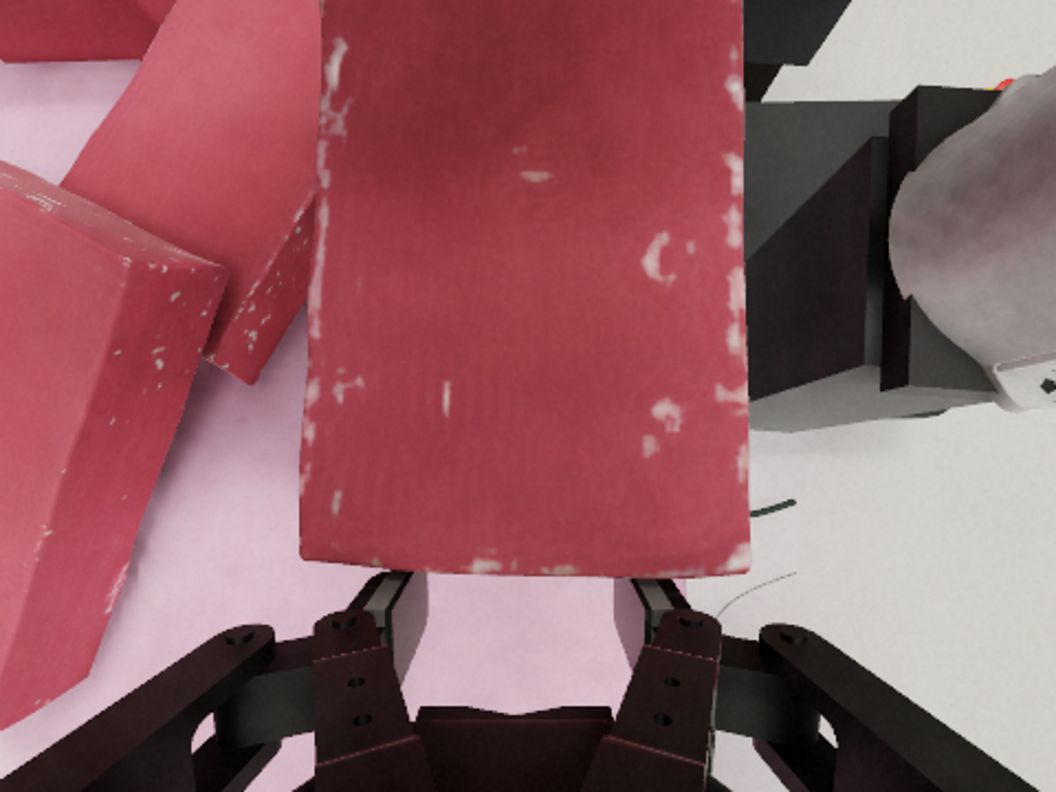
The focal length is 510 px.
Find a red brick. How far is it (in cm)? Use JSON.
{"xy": [546, 309], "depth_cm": 12.9}
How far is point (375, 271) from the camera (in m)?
0.13
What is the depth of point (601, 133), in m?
0.13
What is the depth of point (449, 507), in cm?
12.5
